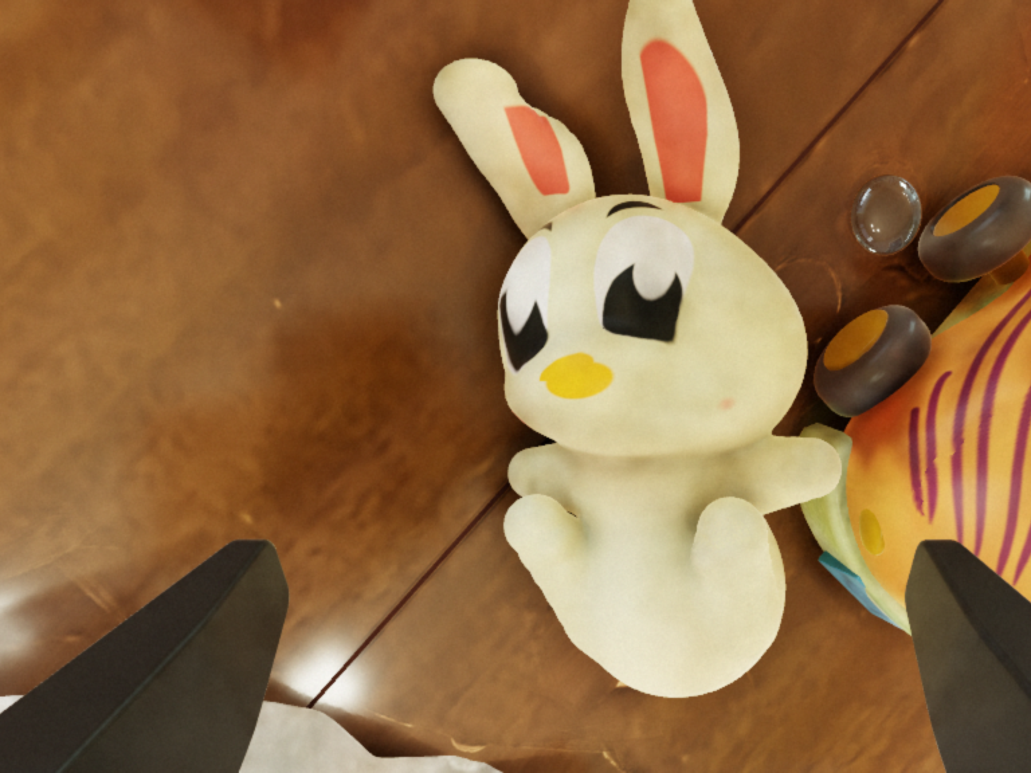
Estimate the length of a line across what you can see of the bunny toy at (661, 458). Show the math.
Physical size ≈ 11.3 cm
Endpoints: (575, 136), (723, 687)
Size in the image = √((723 − 575)² + (687 − 136)²) = 571 px
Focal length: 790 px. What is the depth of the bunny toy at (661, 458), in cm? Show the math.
Depth = focal length × physical size / size in the image = 790 × 11.3 / 571 = 15.6 cm
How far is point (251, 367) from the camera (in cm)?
16.4
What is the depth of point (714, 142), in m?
0.148
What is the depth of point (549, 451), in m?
0.170
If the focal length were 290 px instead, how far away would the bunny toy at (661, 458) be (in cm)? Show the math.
Depth = focal length × physical size / size in the image = 290 × 11.3 / 571 = 5.7 cm
